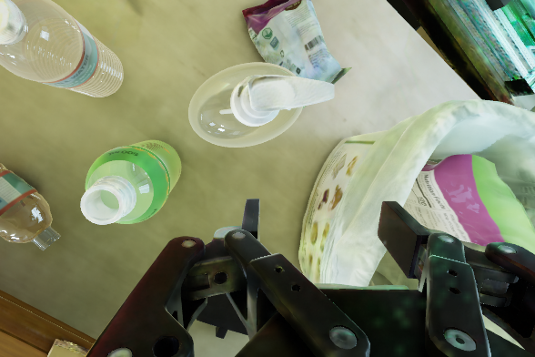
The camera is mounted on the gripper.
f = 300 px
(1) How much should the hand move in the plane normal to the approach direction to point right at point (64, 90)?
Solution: left 10.7 inches, up 2.1 inches
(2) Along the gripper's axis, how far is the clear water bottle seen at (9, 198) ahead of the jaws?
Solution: 6.0 inches
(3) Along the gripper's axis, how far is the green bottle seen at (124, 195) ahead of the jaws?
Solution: 1.3 inches
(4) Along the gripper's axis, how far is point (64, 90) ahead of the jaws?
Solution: 8.8 inches
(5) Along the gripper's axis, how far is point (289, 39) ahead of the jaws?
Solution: 8.8 inches
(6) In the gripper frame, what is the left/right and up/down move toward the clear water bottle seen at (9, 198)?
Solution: left 12.2 inches, down 2.2 inches
